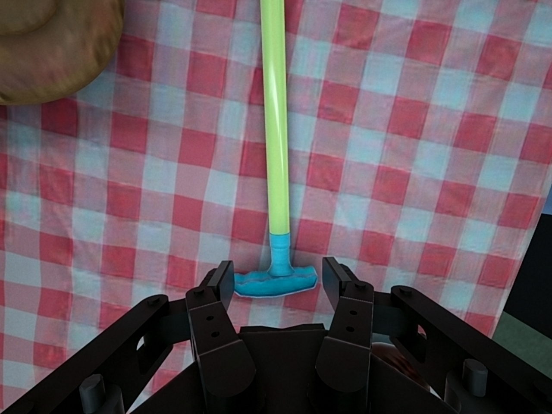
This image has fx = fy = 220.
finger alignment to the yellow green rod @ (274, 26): left: 0 inches, then up: 7 inches
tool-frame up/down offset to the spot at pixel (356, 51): up: 7 inches
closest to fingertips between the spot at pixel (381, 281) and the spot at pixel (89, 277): the spot at pixel (381, 281)
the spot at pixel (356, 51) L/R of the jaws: right
